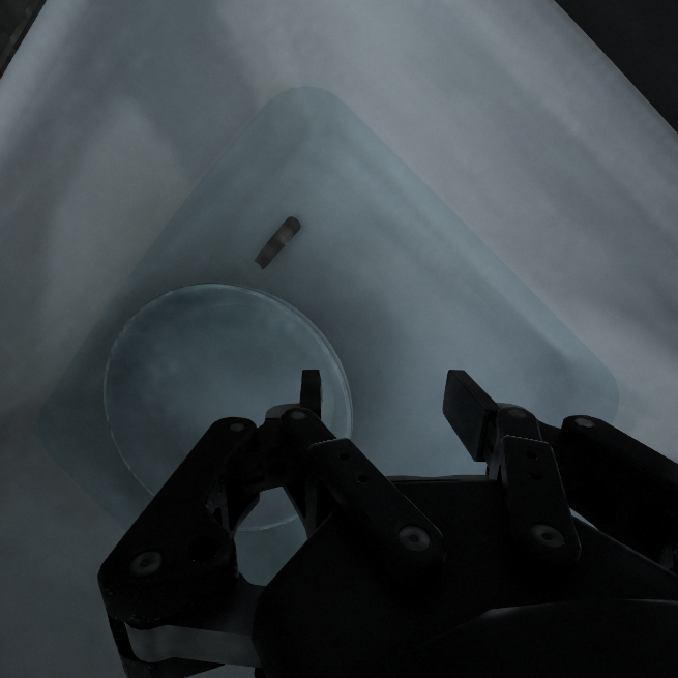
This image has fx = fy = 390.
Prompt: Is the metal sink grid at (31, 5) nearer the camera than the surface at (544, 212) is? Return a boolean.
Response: false

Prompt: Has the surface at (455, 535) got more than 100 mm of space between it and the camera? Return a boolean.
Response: false

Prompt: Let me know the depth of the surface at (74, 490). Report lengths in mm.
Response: ~275 mm

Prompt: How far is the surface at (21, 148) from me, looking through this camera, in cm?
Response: ~13.6 cm

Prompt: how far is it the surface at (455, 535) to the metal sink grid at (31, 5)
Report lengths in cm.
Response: ~45.4 cm

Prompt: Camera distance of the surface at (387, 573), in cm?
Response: ~7.0 cm

